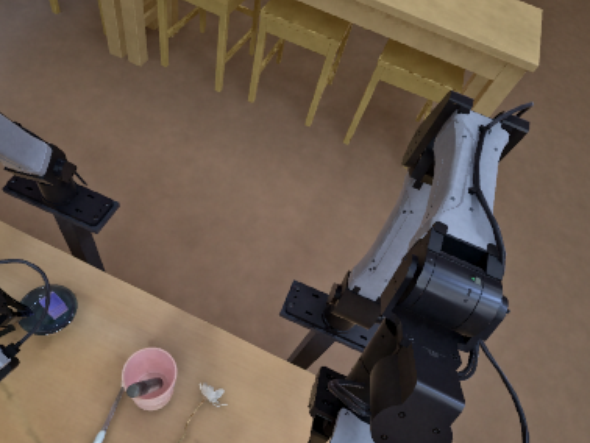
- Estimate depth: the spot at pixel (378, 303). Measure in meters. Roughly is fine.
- It's roughly 0.62m from the lens.
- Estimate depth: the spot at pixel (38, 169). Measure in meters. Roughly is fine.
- It's roughly 0.62m from the lens.
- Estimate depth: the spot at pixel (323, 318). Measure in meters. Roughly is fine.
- It's roughly 0.73m from the lens.
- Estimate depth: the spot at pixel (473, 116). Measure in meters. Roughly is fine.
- It's roughly 0.45m from the lens.
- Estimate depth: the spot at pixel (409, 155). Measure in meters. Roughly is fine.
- It's roughly 0.53m from the lens.
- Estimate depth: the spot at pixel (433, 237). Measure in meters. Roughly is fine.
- It's roughly 0.34m from the lens.
